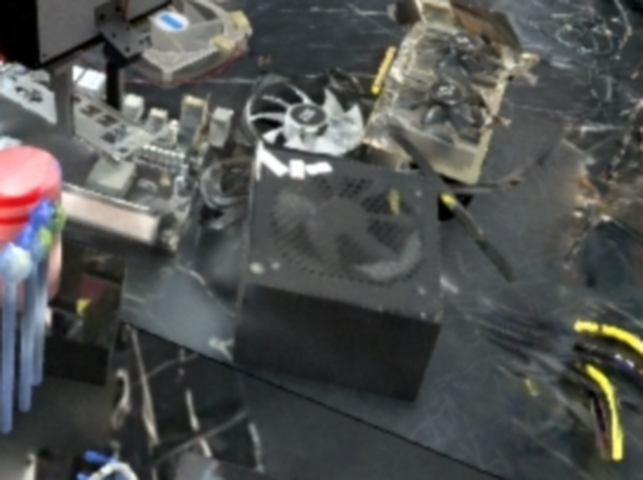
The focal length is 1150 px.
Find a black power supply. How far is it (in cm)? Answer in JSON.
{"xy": [378, 283], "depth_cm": 82.1}
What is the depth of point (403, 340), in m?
0.814
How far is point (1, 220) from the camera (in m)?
0.755
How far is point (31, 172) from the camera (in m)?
0.762
